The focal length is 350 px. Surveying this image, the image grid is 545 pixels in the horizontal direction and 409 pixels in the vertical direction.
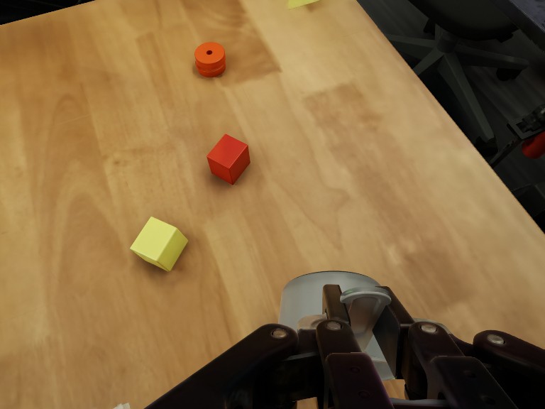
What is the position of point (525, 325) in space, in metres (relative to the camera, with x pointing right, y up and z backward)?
(0.218, -0.104, -0.306)

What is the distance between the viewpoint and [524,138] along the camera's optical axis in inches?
16.08

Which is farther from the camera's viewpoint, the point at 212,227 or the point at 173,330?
the point at 212,227

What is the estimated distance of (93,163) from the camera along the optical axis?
381 millimetres

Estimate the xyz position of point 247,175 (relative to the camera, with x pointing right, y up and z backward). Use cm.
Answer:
(-2.6, 3.0, -37.3)

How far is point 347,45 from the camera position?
45.5cm

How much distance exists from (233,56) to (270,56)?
0.05 m

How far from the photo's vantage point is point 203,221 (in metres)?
0.35

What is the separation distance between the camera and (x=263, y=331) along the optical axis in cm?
11.4

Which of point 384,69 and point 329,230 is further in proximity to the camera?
point 384,69

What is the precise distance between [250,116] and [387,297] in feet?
1.02

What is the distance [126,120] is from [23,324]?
9.00 inches

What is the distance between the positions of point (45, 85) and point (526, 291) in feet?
1.84

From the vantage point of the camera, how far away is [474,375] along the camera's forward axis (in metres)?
0.09

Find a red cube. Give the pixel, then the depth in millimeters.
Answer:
[232,154], 345 millimeters

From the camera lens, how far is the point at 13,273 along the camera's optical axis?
329 millimetres

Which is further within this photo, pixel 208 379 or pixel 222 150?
pixel 222 150

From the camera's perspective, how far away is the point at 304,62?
443mm
